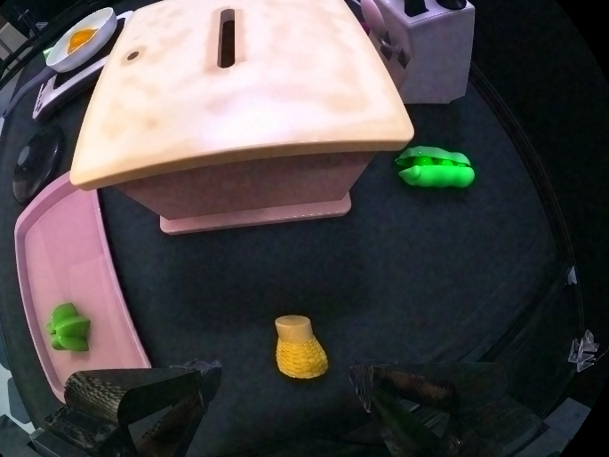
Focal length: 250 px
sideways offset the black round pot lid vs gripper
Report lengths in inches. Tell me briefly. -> About 11.8 inches left.
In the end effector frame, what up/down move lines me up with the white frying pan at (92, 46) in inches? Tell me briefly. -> Go 11.4 inches up.
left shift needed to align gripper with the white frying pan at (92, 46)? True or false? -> True.
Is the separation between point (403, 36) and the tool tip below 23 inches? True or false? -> True.
